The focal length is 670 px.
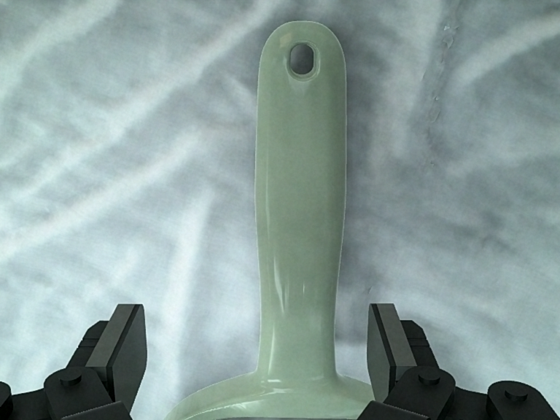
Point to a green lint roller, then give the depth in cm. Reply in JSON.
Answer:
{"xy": [295, 362], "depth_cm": 22.2}

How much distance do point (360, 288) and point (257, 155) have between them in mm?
74

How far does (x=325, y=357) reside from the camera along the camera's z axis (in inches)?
8.78

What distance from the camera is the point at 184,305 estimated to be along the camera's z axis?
0.861 feet

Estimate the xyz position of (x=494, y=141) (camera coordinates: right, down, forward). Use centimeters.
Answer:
(7.7, -2.4, 24.1)

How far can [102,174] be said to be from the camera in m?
0.249

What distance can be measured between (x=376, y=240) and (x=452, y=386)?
10.3 centimetres

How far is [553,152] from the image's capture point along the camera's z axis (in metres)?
0.240

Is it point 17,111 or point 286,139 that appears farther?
point 17,111

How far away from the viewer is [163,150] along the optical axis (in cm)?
24.6

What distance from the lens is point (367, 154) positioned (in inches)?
9.69

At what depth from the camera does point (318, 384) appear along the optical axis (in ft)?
0.740

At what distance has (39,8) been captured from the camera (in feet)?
0.756

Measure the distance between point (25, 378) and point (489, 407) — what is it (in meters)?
0.199

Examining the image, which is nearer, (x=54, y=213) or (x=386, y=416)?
(x=386, y=416)

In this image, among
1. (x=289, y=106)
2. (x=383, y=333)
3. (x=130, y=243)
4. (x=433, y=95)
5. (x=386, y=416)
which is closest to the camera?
(x=386, y=416)

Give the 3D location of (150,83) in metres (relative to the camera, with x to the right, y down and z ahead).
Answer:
(-0.046, -0.045, 0.239)

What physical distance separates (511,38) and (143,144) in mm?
134
